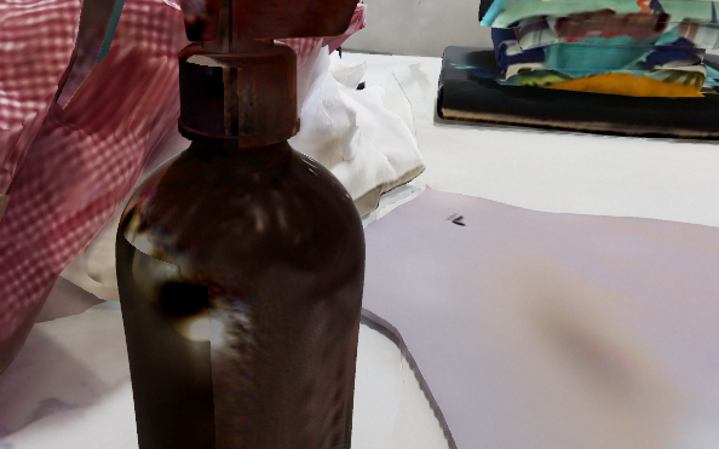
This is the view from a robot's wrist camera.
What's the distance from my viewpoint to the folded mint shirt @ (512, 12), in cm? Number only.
66.7

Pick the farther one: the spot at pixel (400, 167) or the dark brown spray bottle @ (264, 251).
spot at pixel (400, 167)

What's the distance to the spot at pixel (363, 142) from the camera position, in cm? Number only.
47.5

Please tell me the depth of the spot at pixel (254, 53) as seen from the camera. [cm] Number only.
16.8

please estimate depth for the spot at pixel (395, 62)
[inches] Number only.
35.6

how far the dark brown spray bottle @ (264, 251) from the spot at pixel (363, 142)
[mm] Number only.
314

